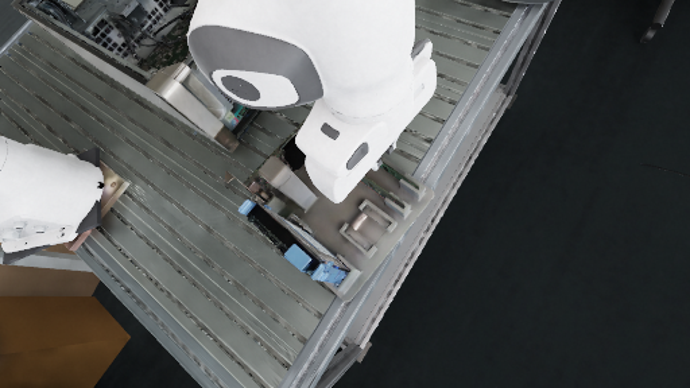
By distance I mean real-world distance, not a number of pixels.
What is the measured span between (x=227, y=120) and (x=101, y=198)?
11.57 inches

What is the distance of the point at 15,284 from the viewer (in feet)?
3.919

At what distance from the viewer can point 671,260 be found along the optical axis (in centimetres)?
106.2

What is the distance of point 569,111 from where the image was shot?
4.281 ft

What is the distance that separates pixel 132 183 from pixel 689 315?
1.661 meters

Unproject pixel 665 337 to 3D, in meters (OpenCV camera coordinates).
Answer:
(1.053, 0.472, 0.999)

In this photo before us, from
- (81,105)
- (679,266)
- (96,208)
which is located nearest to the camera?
(96,208)

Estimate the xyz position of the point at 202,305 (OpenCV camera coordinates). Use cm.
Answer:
(-22.6, 17.7, 48.2)

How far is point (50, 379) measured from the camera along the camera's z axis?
113.6 centimetres

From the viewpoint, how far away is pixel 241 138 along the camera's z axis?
573 millimetres

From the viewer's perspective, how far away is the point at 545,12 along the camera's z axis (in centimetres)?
88.7

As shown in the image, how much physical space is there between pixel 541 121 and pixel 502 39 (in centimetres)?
97.8

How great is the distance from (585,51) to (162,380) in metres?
2.356

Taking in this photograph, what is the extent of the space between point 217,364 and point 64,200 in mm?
391

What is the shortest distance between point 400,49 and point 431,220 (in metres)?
0.986

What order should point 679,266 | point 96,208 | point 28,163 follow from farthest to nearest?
point 679,266
point 96,208
point 28,163

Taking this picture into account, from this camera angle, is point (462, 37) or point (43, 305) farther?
point (43, 305)

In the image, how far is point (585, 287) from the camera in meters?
1.088

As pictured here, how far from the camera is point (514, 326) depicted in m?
1.094

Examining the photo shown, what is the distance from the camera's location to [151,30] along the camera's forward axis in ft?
2.312

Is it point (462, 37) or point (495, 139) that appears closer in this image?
point (462, 37)

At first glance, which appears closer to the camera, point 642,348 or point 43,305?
point 642,348

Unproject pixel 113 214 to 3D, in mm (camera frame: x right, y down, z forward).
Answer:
(-439, 40, 576)
